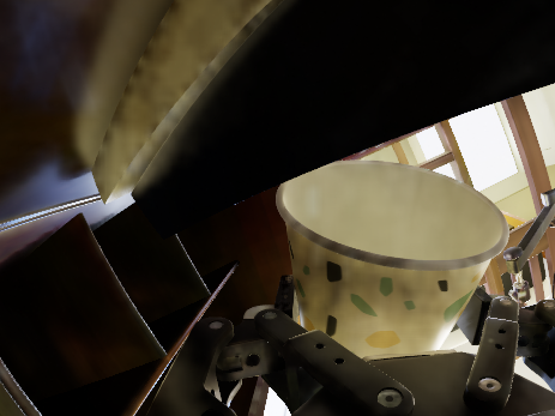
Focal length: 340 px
What's the depth of the book @ (554,16) in this frame? Reply in plain English.
Maybe 27 mm.

Depth estimate for the surface at (155,285), please. Reply in plain English.
I'd say 356 mm.

Give me the depth of the surface at (64,206). Reply in plain English.
I'd estimate 186 mm.

Hey, which is nearer the camera, the surface at (387,198) or the surface at (254,302)? Reply in plain English.
the surface at (387,198)

From the camera, how far is the surface at (513,113)? Reply in plain English.
The depth is 837 mm.

Compute the depth of the surface at (166,173) in camera coordinates. Reply in plain English.
Roughly 120 mm.

Please report the distance between the lens and the surface at (31,134). Reply in plain English.
The surface at (31,134) sits about 87 mm away.

What's the straight distance from the surface at (31,134) over to the book @ (554,16)? Reply in plain English.
Close to 125 mm.

